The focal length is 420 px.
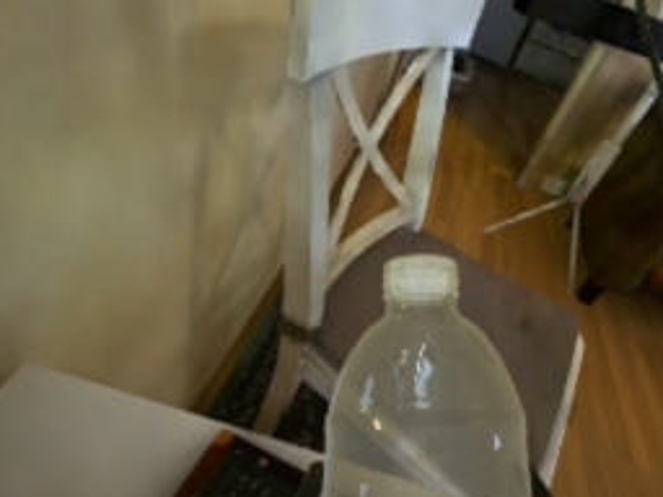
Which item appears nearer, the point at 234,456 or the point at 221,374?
the point at 234,456

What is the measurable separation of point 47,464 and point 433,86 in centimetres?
65.7

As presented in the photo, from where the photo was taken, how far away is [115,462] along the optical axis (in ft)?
1.096

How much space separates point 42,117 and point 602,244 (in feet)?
5.587

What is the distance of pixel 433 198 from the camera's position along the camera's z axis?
1870mm

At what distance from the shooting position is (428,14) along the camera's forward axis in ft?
1.850

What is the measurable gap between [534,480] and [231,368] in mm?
1047

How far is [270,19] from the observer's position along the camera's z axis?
619 millimetres

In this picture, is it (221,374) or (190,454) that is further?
(221,374)

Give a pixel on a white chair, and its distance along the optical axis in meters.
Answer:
(322,16), 0.374 meters

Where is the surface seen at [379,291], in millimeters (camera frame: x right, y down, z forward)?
(91, 71, 711)

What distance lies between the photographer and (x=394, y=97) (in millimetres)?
628

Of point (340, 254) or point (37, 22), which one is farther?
point (340, 254)

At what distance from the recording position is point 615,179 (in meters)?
1.567

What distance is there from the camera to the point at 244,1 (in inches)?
21.00

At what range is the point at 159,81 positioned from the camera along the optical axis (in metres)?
0.444

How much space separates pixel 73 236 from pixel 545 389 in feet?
2.110

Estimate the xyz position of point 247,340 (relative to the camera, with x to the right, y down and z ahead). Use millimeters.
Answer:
(-199, 239, 1168)
